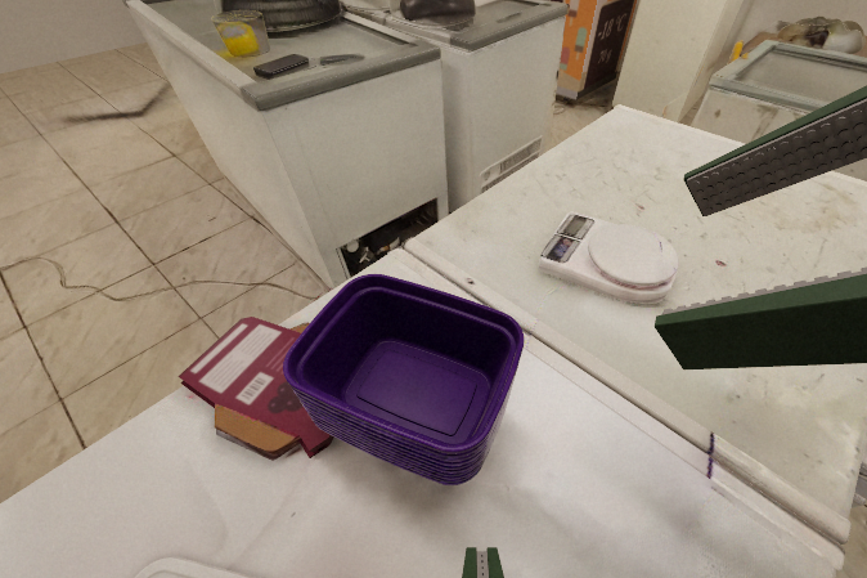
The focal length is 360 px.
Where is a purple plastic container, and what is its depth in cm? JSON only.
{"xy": [403, 343], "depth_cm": 36.8}
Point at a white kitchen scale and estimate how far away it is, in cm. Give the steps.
Pixel: (612, 261)
Endpoints: (548, 242), (676, 274)
Span in pixels = sqrt((676 - 548)^2 + (274 - 242)^2) = 132 px
Actual span: about 17.6 cm
Distance from the camera = focal length * actual span / span in pixels = 360 * 17.6 / 132 = 48.0 cm
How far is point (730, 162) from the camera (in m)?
0.159
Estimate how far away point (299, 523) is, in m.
0.332
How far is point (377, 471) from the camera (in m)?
0.360
